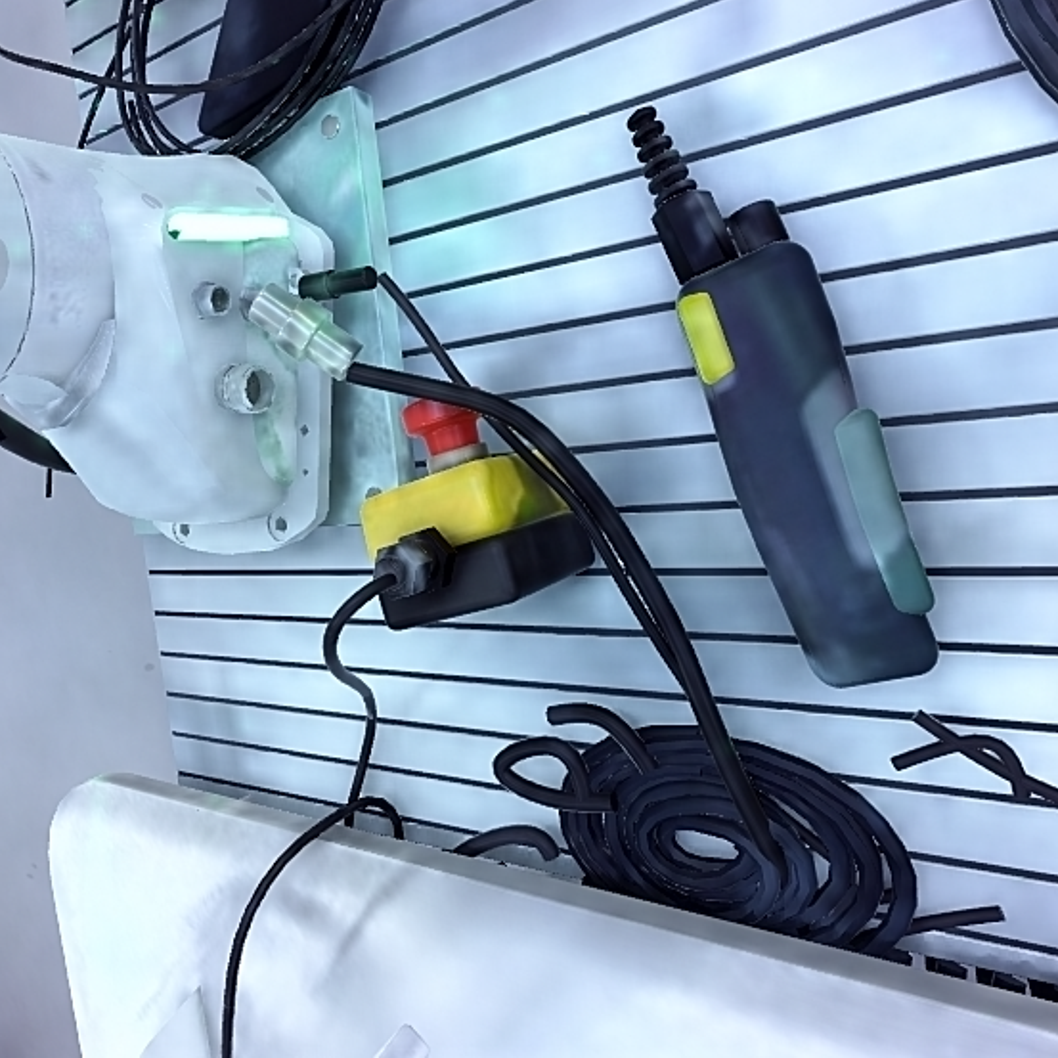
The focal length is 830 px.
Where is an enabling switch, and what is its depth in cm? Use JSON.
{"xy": [825, 576], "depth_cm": 30.8}
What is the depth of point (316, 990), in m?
0.47
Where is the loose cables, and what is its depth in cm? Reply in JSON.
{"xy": [211, 87], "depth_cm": 40.6}
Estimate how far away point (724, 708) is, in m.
0.38
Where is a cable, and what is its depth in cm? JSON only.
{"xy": [236, 949], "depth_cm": 41.5}
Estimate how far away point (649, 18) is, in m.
0.35
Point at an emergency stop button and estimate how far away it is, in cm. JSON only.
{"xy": [475, 530], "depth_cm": 33.7}
